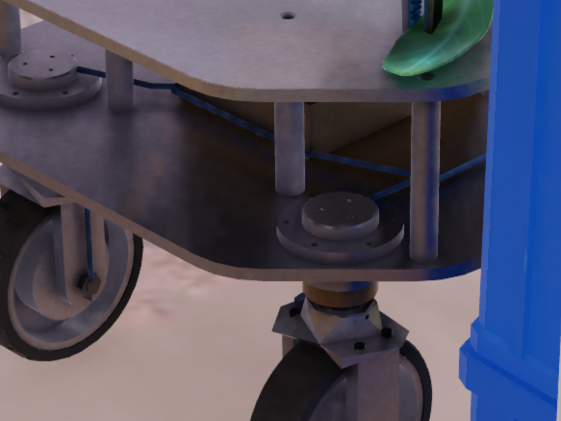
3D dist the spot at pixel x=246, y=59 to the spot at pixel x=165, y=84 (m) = 0.28
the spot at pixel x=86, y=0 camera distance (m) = 1.90
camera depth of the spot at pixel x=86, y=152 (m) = 2.00
